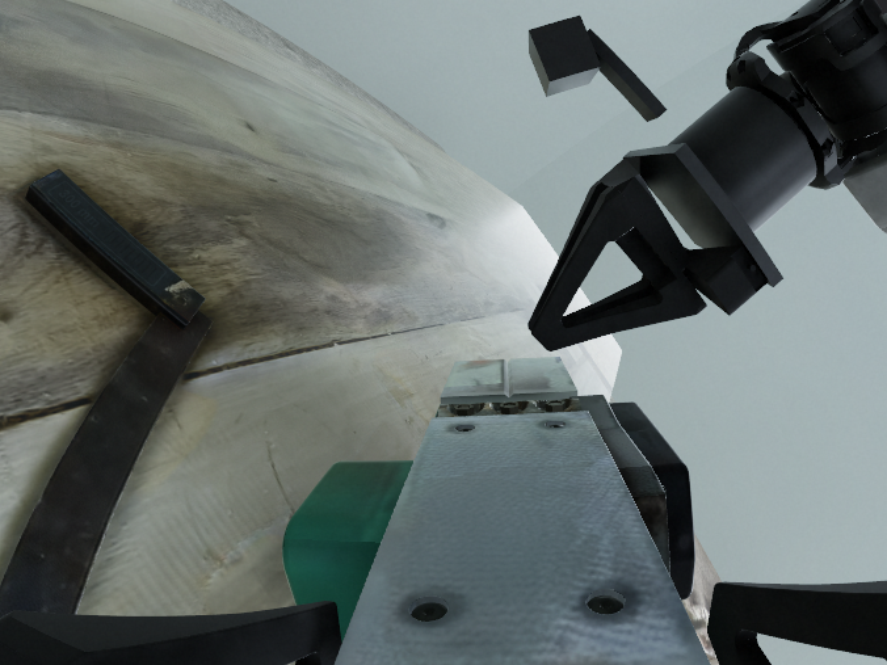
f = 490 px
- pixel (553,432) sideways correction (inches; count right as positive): 0.6
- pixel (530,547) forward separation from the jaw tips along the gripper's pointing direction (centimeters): 2.1
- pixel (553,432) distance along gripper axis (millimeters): 101
